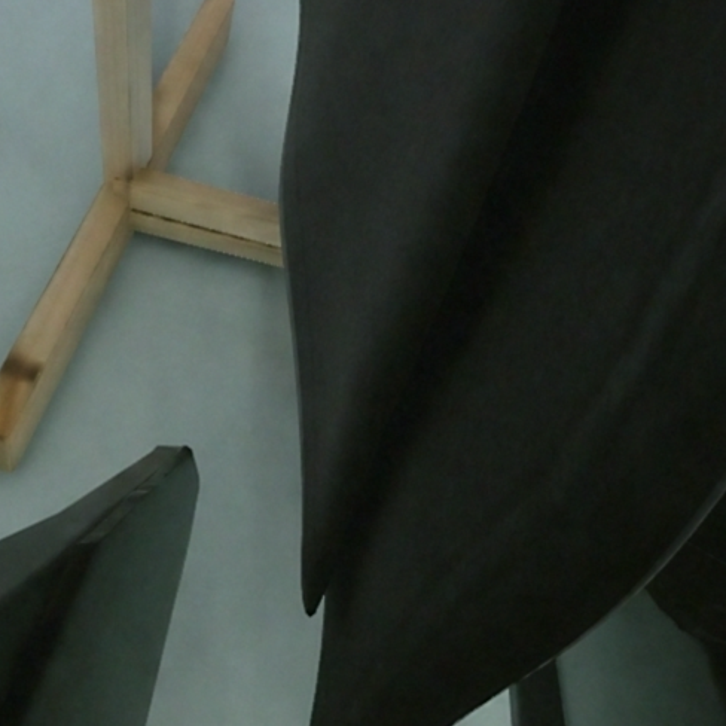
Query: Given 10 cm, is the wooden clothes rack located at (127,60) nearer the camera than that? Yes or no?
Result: No
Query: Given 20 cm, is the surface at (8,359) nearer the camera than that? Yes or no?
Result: No
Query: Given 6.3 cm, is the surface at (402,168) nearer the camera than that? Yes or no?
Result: No
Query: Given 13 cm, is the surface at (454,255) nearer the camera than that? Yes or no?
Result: Yes
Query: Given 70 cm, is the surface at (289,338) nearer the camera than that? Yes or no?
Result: Yes
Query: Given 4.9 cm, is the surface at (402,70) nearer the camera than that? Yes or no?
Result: No
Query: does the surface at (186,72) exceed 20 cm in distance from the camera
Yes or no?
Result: Yes
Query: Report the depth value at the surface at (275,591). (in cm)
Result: 30.9 cm
